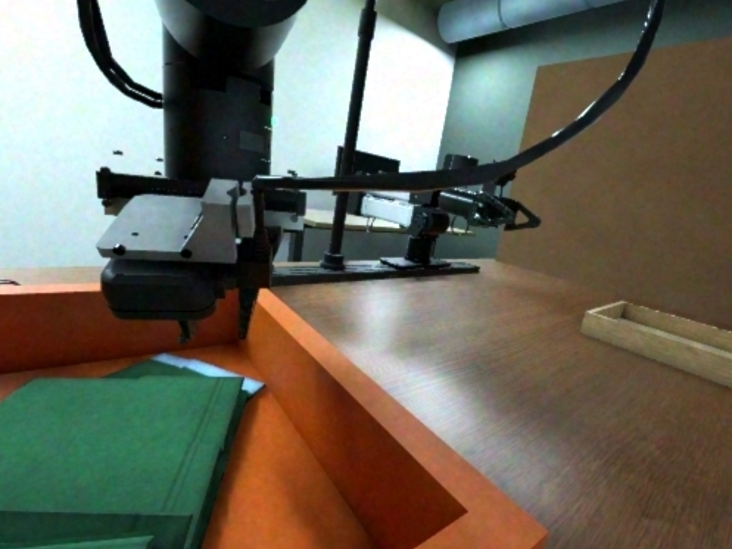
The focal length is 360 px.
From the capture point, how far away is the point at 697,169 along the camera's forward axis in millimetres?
866

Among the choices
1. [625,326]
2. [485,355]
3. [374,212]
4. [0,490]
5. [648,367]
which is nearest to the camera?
[0,490]

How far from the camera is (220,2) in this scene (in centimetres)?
11.3

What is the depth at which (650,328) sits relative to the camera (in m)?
0.683

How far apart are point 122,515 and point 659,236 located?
47.85 inches

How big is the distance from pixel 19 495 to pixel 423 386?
29.4 centimetres

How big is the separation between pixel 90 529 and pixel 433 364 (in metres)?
0.337

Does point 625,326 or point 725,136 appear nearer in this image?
point 625,326

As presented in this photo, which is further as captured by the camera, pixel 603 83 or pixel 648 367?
pixel 603 83

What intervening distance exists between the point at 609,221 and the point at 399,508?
114.1 cm

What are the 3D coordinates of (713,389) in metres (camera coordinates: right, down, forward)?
(0.465, 0.152, 0.456)

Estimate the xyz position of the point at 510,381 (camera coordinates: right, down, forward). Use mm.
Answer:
(167, 122, 402)

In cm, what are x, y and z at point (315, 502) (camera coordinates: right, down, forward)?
(-2.8, 13.4, 21.5)

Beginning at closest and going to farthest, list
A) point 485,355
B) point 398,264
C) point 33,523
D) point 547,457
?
point 33,523, point 547,457, point 485,355, point 398,264

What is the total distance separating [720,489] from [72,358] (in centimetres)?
54.2

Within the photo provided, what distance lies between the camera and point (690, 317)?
0.856m

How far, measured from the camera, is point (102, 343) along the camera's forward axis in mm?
326

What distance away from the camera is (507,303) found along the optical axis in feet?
2.406

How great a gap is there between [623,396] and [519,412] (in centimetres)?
16.2

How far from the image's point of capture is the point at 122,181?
178 mm

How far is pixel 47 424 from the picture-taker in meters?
0.231

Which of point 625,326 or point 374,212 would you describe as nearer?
point 625,326

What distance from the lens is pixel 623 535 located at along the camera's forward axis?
0.223 metres
